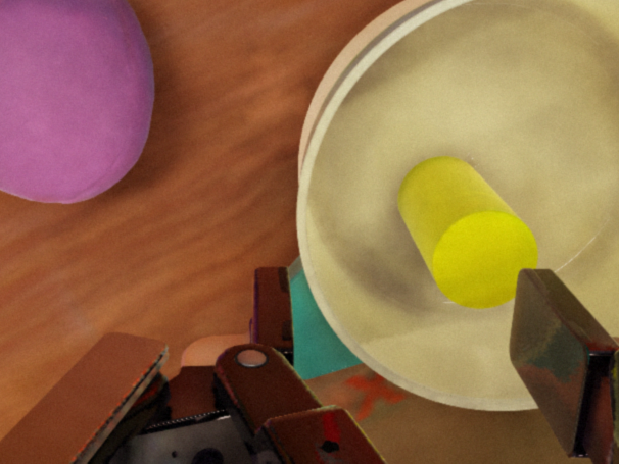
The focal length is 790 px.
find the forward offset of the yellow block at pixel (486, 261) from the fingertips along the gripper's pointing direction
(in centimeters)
~4.7 centimeters.

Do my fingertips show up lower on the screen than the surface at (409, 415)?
No.

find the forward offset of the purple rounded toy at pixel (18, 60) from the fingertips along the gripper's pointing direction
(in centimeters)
~5.1 centimeters.

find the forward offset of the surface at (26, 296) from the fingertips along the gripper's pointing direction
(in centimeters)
~10.8 centimeters.

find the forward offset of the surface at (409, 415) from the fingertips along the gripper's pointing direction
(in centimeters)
~9.1 centimeters.

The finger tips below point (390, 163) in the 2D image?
Yes.

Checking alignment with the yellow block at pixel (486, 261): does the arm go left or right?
Right.

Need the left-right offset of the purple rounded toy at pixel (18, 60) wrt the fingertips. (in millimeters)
Left 92 millimeters.

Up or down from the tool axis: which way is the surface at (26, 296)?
Down.

